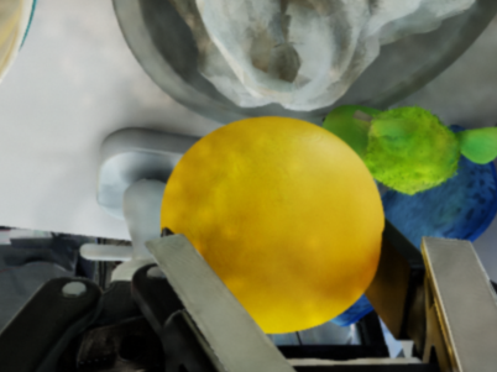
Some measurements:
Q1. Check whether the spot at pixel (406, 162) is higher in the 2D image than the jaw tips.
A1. Yep.

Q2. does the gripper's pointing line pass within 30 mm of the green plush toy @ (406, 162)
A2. Nope.

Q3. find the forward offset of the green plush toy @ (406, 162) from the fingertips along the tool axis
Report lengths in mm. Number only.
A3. 53

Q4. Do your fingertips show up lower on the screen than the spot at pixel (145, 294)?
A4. Nope.

